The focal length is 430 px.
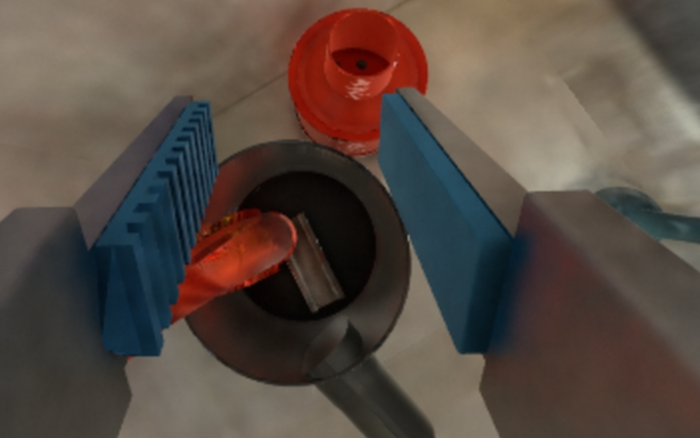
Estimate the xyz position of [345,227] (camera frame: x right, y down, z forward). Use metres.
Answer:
(-0.010, 0.005, 0.385)

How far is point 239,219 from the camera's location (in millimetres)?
278

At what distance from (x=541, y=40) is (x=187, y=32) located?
0.314 m

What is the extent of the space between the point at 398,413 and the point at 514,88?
0.960 ft

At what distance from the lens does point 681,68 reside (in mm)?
361

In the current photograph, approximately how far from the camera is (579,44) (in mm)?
394

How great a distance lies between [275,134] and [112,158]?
0.147m

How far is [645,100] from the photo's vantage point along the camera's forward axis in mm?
390

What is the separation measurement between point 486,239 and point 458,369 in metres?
0.350

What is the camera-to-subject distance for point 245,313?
1.100 feet

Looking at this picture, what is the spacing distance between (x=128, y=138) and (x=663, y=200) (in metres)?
0.461

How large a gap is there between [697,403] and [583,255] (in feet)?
0.034

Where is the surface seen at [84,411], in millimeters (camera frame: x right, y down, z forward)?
(-25, 18, 39)

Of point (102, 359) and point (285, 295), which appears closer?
point (102, 359)

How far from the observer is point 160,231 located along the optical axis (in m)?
0.049

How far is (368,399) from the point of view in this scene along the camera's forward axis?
0.821 ft

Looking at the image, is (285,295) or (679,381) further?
(285,295)

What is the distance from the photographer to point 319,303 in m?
0.379

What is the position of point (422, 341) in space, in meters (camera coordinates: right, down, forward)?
(0.055, 0.099, 0.393)

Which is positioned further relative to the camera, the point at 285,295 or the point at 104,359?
the point at 285,295

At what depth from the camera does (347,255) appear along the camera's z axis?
38.5cm
